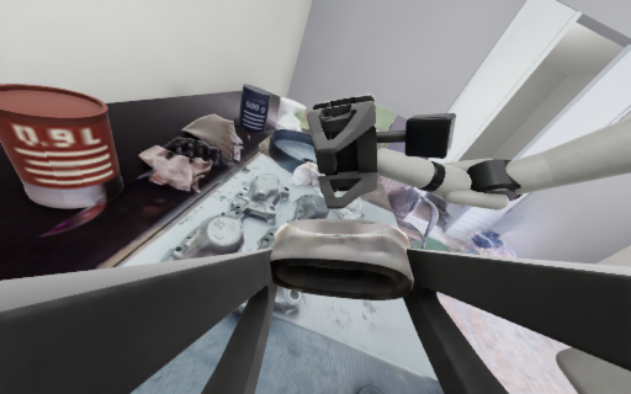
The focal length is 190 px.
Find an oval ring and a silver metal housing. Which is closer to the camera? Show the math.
Oval ring: pixel (318, 251), depth ≈ 5.6 cm
Silver metal housing: pixel (263, 198), depth ≈ 33.4 cm
Depths: 5.6 < 33.4
Closer to the camera: oval ring
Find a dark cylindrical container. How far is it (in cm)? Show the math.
Position in the image: (252, 96)
Edge pixels: (250, 131), (257, 87)
Size in pixels = √((257 - 250)² + (131 - 87)²) = 45 px
Physical size ≈ 13.6 cm
Distance = focal length × physical size / size in pixels = 190 × 13.6 / 45 = 57.4 cm
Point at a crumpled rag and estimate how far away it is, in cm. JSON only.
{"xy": [159, 156], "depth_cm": 33.2}
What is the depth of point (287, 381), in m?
0.19
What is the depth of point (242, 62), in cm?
98.7
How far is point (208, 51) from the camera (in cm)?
74.5
